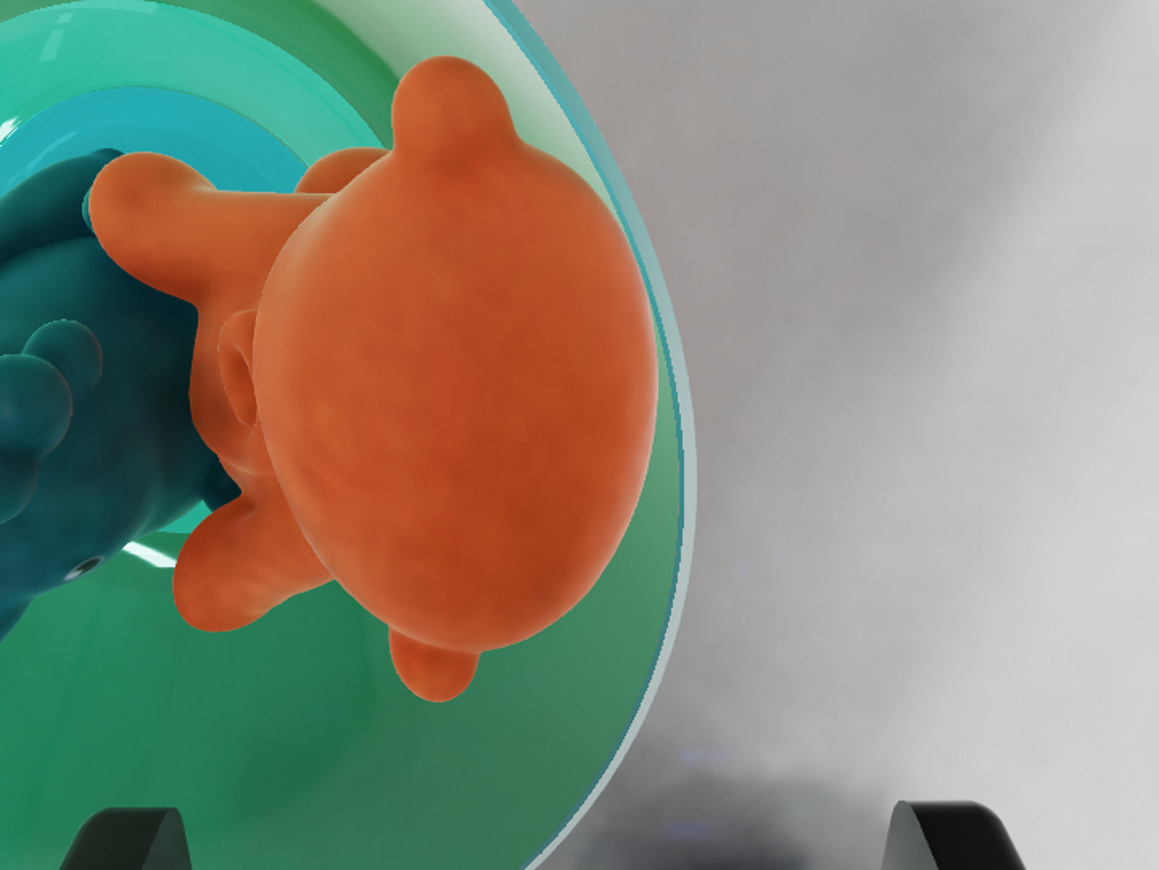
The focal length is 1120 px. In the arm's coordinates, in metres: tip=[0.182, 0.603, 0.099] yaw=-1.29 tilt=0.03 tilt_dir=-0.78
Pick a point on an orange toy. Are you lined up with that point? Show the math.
Orange toy: pixel (420, 468)
Going straight down, the gripper lands at: (527, 420)
Offset right in the image ≈ -0.009 m
Offset up in the image ≈ 0.027 m (measured in the arm's xy plane; from this camera angle, the point appears below the landing spot)
Image right, in the arm's axes = (cos(yaw), sin(yaw)) = (cos(-1.29), sin(-1.29)) = (0.277, -0.961)
Image up, in the arm's axes = (-sin(yaw), cos(yaw)) = (0.961, 0.277)
Move = offset right × image right + offset up × image up = -0.009 × (0.277, -0.961) + 0.027 × (0.961, 0.277) = (0.023, 0.016) m
New position = tip + move = (0.182, 0.603) + (0.023, 0.016) = (0.205, 0.619) m
Length of the move = √(0.023² + 0.016²) = 0.028 m
Lined up (within 0.02 m)? 0.028 ≥ 0.02, so no
